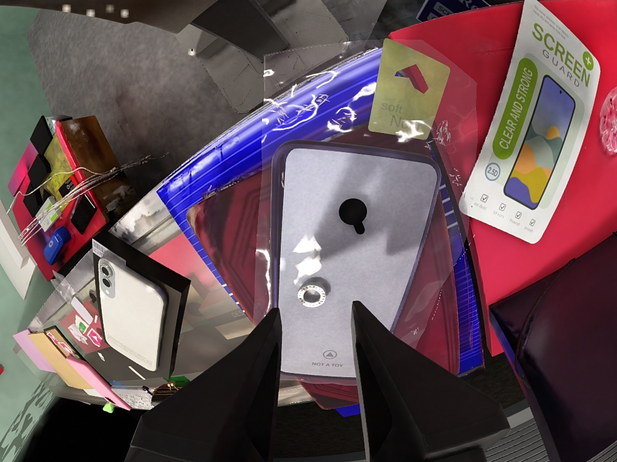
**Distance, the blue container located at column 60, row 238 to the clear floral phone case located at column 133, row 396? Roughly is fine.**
76 centimetres

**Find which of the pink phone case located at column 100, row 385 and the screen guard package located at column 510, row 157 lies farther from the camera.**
the pink phone case

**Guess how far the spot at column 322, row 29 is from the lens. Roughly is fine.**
76 centimetres

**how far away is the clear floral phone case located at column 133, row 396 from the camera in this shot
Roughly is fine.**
34 centimetres

